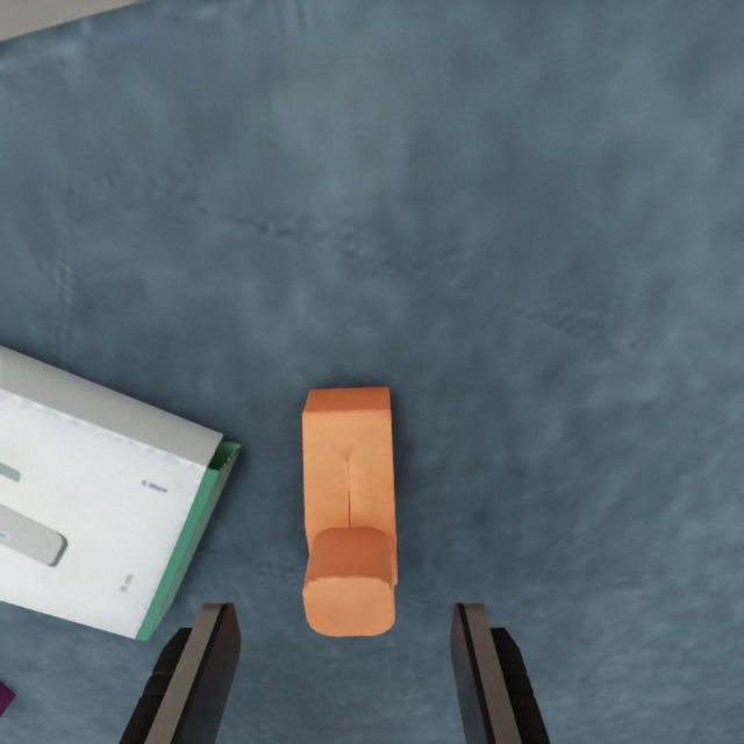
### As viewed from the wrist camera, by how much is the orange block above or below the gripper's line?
2.1cm up in the tool frame.

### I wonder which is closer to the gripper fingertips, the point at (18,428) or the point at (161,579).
The answer is the point at (161,579).

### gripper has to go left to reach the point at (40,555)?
yep

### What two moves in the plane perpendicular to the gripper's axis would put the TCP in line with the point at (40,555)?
Shift 12.9cm left and 2.8cm down.

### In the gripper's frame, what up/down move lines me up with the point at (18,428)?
It's 3.4cm up in the gripper's frame.

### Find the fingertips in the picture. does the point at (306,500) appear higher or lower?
The point at (306,500) is higher in the picture.

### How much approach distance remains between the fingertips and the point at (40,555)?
The point at (40,555): 4.8cm.

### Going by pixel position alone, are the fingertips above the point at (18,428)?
Nope.

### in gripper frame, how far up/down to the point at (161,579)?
Move 4.2cm down.

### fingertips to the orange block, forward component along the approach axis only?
The orange block: 4.0cm.

